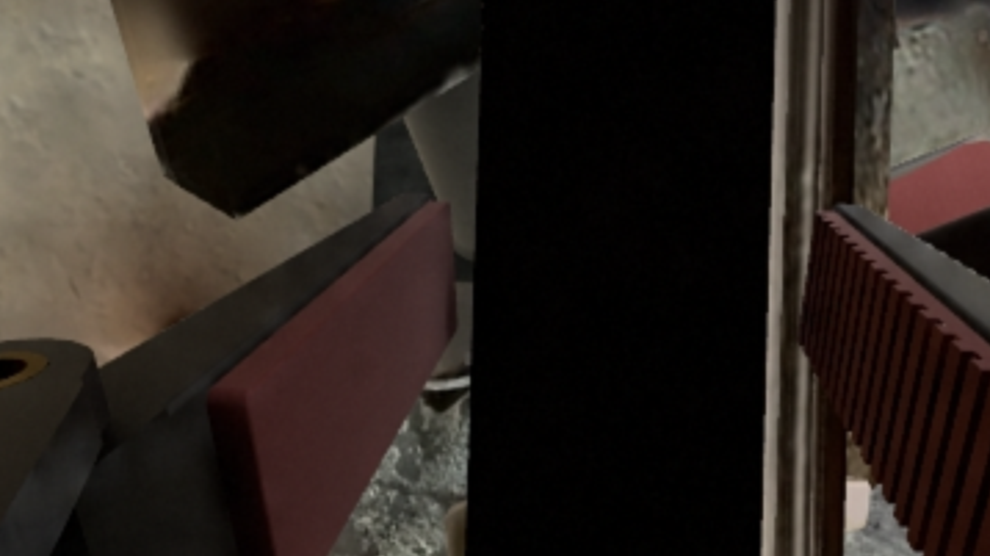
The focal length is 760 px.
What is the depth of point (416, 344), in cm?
10.0
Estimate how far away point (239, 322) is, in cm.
6.5
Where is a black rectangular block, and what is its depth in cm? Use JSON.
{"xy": [573, 391], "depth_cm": 11.6}
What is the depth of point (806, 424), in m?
0.140
